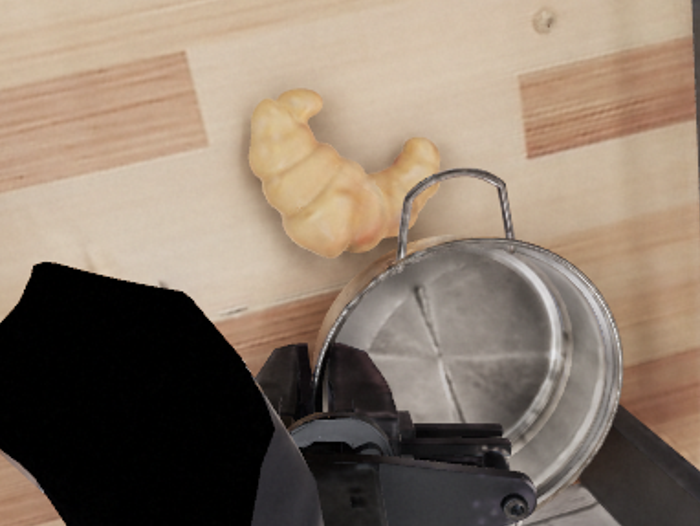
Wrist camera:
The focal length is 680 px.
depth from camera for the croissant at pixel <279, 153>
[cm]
Roughly 20.4 centimetres.
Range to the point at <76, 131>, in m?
Roughly 0.209 metres.
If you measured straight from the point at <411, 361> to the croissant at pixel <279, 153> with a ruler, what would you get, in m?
Roughly 0.082 metres.
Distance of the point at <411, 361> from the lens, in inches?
Roughly 9.0 inches.
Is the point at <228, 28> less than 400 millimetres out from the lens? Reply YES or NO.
YES.
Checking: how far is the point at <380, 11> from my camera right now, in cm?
Roughly 22.0 centimetres.
